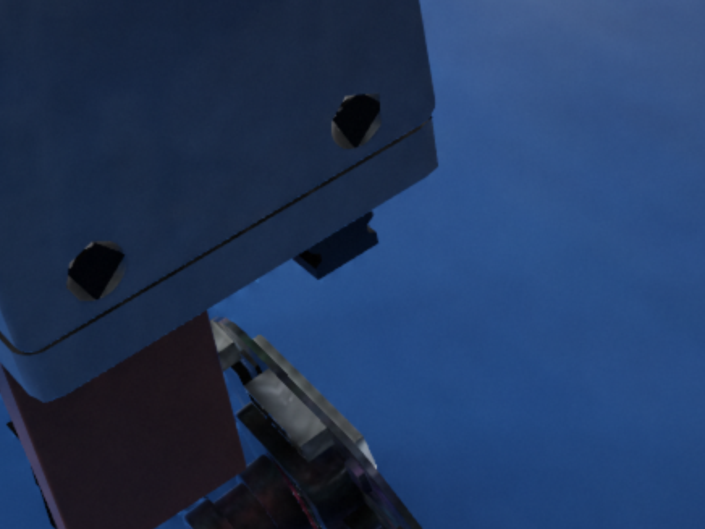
1. Camera-to-point <542, 303> range?
37.7 centimetres.
2. Camera-to-point <573, 109> range?
47.7 centimetres.
3. Camera-to-point <211, 227> range?
14.4 centimetres.
